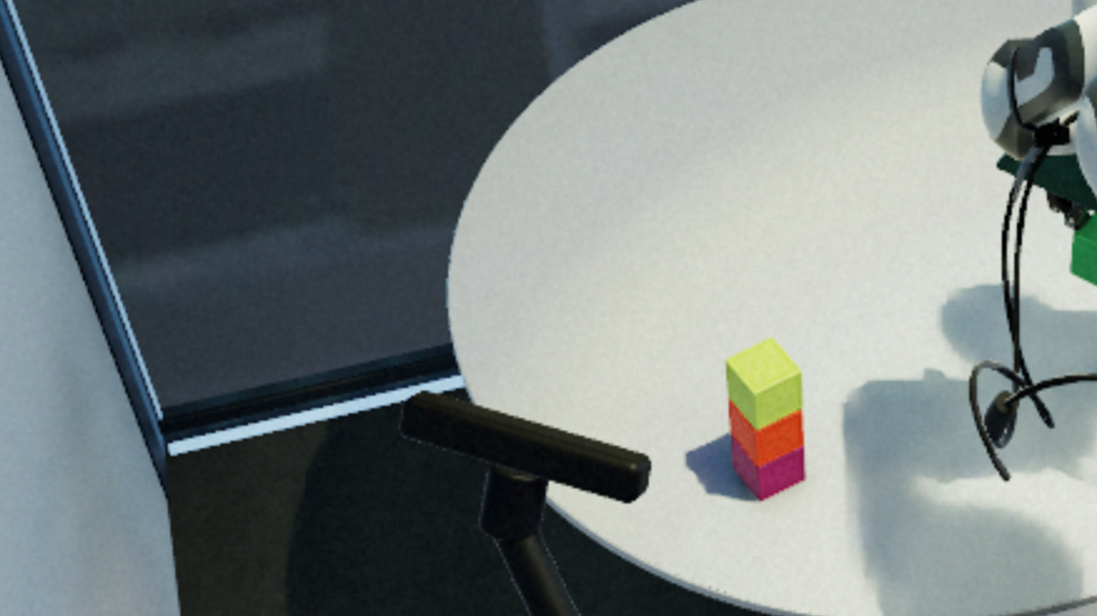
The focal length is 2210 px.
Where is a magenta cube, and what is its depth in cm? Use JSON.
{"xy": [777, 472], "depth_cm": 214.8}
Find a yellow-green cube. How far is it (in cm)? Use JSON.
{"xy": [772, 396], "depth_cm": 206.7}
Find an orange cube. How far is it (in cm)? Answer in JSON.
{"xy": [757, 446], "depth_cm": 210.4}
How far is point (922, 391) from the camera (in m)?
2.25
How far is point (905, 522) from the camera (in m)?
2.14
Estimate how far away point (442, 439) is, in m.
1.48
